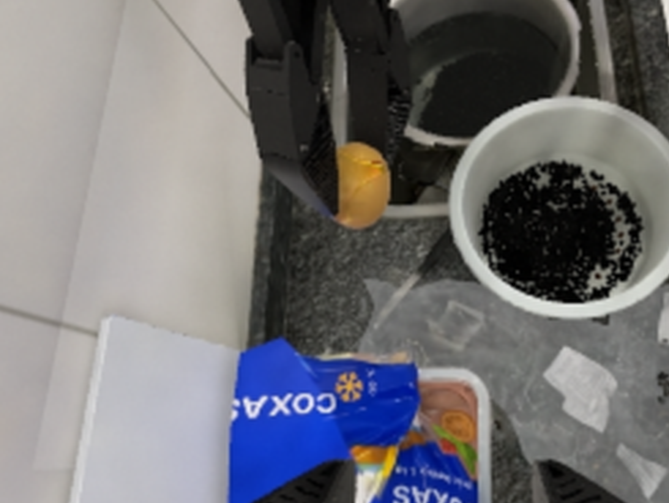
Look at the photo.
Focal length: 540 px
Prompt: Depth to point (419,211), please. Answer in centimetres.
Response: It's about 68.5 cm away.

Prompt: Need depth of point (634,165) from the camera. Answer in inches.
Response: Estimated at 22.2 in.

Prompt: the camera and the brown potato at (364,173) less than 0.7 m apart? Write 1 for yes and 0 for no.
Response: 1

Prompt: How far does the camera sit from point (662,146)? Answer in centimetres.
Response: Approximately 50.8 cm.

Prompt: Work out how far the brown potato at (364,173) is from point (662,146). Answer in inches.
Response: roughly 15.6 in

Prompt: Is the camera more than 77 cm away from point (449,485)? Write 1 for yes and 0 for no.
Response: 0

